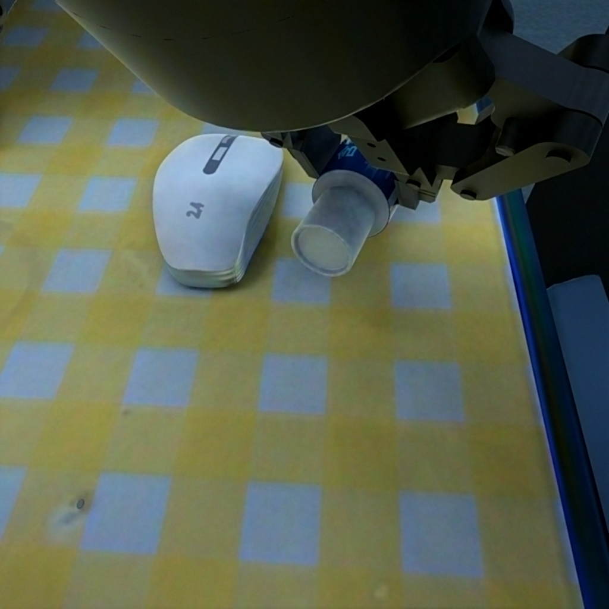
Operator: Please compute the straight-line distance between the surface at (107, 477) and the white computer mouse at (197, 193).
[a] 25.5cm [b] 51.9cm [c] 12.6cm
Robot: [c]
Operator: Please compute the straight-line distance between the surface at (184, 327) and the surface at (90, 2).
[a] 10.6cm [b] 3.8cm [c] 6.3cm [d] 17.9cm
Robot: [d]
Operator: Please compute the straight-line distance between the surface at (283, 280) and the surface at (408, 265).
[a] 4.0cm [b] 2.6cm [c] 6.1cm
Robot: [c]
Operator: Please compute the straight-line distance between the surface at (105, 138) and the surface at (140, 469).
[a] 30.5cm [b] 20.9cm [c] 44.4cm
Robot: [b]
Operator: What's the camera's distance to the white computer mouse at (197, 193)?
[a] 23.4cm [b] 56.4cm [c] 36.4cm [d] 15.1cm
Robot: [a]
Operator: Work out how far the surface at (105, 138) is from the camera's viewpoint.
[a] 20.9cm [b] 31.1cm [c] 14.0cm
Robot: [b]
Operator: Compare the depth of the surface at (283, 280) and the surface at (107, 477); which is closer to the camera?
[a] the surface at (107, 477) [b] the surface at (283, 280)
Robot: [a]
